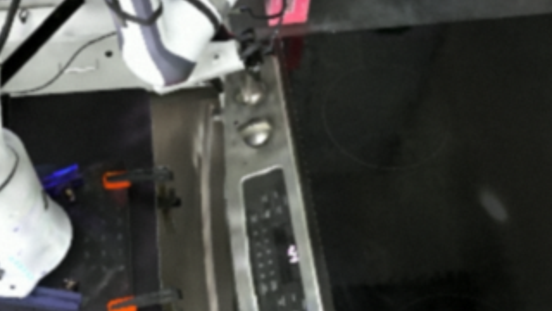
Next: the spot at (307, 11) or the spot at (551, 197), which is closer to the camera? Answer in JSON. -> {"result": "spot at (551, 197)"}
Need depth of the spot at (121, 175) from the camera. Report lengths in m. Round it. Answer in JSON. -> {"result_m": 1.09}
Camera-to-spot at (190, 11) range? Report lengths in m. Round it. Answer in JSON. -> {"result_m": 0.85}
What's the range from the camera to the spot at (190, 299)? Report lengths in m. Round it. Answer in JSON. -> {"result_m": 1.95}
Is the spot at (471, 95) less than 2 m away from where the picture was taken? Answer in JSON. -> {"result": true}
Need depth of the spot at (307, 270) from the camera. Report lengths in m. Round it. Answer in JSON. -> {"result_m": 1.03}
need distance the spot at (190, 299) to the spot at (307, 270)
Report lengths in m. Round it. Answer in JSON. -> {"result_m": 0.99}
